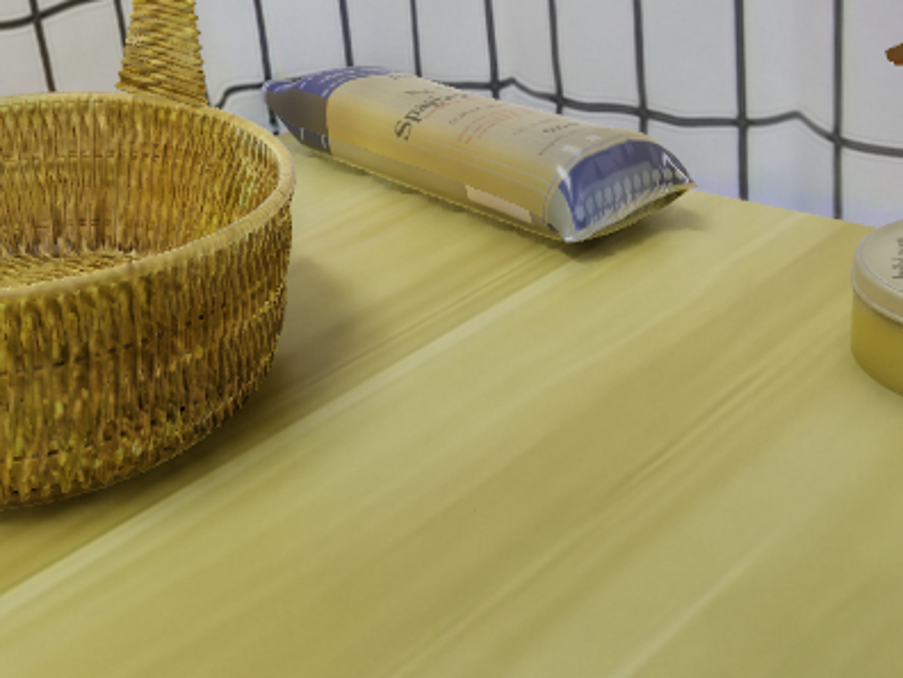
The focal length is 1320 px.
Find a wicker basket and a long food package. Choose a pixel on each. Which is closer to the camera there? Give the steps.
Wicker basket: pixel (158, 302), depth ≈ 43.8 cm
Long food package: pixel (409, 149), depth ≈ 69.1 cm
Depths: 43.8 < 69.1
Closer to the camera: wicker basket
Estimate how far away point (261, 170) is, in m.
0.572
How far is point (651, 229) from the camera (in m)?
0.629
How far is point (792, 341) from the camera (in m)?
0.511
